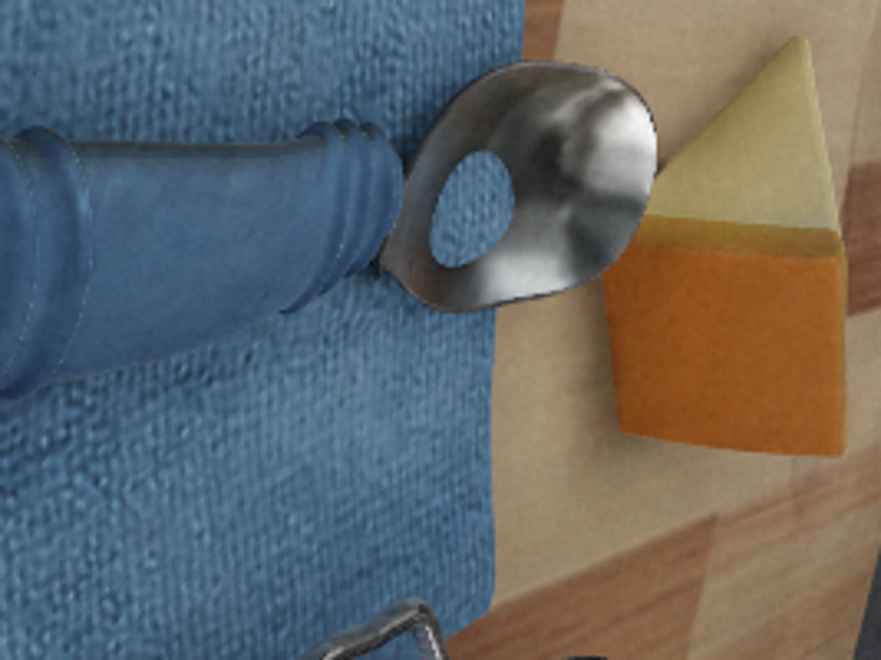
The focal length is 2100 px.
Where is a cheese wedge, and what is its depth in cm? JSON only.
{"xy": [714, 328], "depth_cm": 29.0}
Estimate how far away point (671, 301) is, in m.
0.29
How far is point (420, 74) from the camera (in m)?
0.23
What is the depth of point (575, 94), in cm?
24.7
